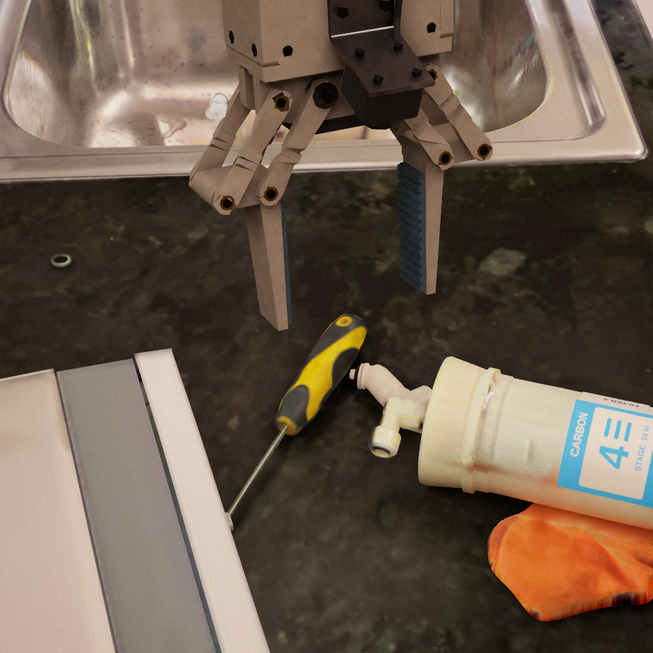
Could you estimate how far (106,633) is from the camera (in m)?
0.305

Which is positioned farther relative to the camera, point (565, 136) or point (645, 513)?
point (565, 136)

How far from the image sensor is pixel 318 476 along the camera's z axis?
0.687 metres

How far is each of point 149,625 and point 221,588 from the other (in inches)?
0.72

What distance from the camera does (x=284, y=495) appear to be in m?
0.677

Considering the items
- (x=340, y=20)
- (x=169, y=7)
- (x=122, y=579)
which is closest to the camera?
(x=122, y=579)

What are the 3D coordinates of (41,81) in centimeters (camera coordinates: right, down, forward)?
(-22.8, -19.6, 109.7)

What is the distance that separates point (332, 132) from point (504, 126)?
145 millimetres

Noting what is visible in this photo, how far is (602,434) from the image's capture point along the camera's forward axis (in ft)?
2.049

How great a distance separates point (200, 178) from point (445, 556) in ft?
0.733

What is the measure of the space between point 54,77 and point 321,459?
1.892 ft

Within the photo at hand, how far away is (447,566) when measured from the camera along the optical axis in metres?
0.642

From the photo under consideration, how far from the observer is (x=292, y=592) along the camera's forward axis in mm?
632

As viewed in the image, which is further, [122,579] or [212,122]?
[212,122]

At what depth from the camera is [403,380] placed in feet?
2.427

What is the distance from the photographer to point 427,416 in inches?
25.17

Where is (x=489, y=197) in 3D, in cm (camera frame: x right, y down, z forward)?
(10.3, -8.2, 86.7)
